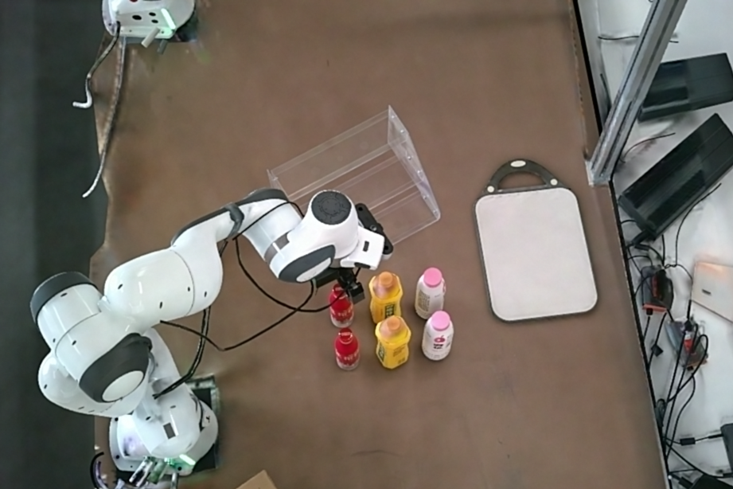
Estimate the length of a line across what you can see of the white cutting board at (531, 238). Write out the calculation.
Physical size ≈ 24.9 cm
Edge pixels: (479, 248), (584, 230)
Size in the image = √((584 − 479)² + (248 − 230)²) = 107 px
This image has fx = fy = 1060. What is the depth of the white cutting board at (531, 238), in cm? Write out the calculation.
Distance = focal length × physical size / size in the image = 1060 × 24.9 / 107 = 246.7 cm
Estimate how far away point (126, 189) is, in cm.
245.6
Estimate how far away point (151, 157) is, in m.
2.489
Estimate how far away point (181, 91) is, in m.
2.556
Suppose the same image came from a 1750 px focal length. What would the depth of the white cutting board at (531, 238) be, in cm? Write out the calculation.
Distance = focal length × physical size / size in the image = 1750 × 24.9 / 107 = 407.2 cm
